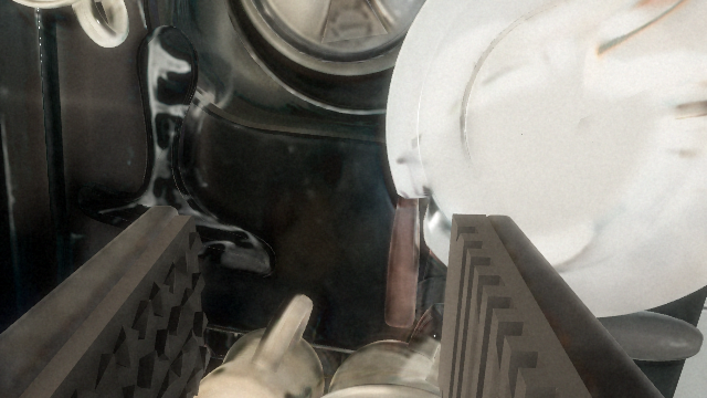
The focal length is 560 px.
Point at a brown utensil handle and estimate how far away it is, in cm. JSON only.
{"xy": [402, 229], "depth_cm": 40.0}
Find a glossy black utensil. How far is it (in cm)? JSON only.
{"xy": [162, 108], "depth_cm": 37.7}
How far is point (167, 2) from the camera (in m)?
0.45
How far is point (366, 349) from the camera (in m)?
0.32
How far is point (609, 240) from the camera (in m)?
0.37
